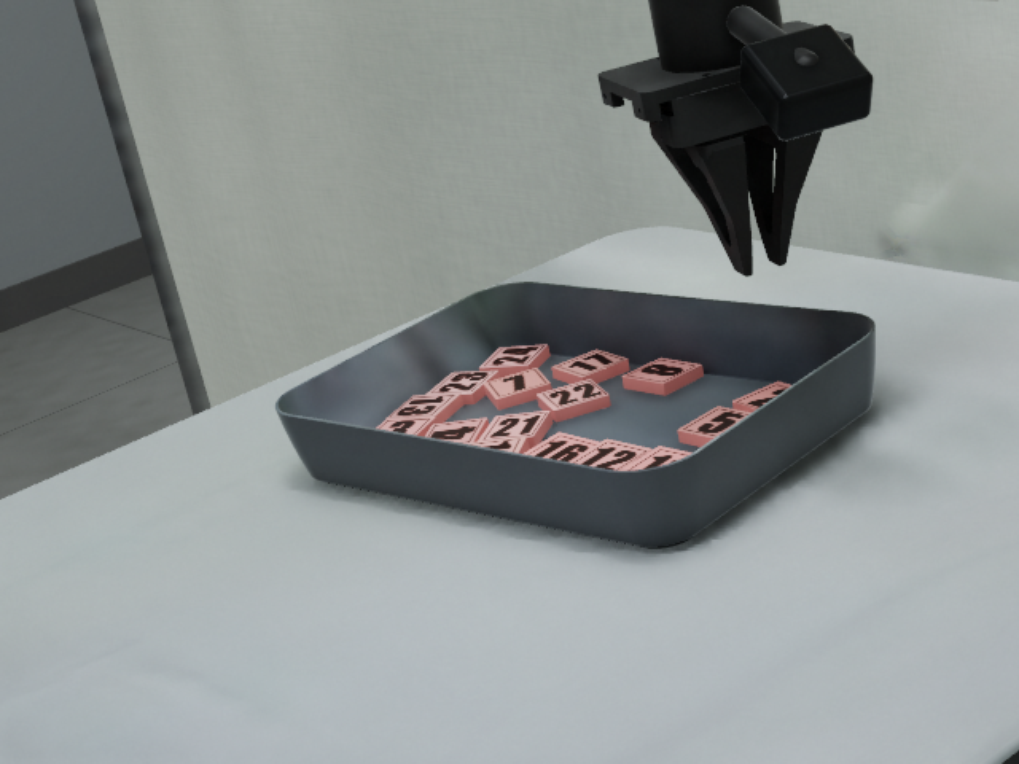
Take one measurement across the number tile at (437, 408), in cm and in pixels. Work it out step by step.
Real size ≈ 3.3 cm
Edges: (398, 408), (460, 408)
Apparent size = 460 - 398 = 62 px
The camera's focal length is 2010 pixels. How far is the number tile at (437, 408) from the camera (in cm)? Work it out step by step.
Depth = focal length · real size / apparent size = 2010 · 3.3 / 62 = 107.0 cm
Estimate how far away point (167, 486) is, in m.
1.04
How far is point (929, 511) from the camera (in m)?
0.85
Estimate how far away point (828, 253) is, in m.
1.19
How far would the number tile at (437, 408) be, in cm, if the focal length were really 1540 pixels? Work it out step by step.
Depth = focal length · real size / apparent size = 1540 · 3.3 / 62 = 82.0 cm
